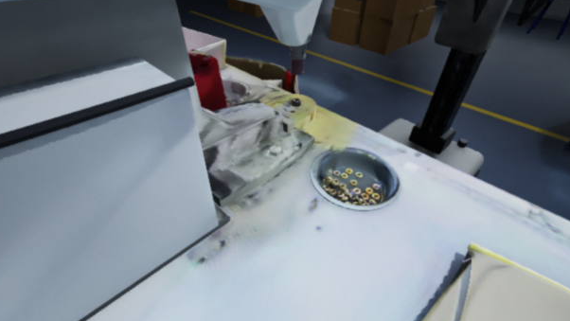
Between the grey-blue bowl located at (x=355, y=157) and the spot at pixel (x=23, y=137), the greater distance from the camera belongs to the grey-blue bowl located at (x=355, y=157).
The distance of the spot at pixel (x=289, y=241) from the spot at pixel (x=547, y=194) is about 169.9 centimetres.
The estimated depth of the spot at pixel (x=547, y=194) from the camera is 137.2 centimetres.
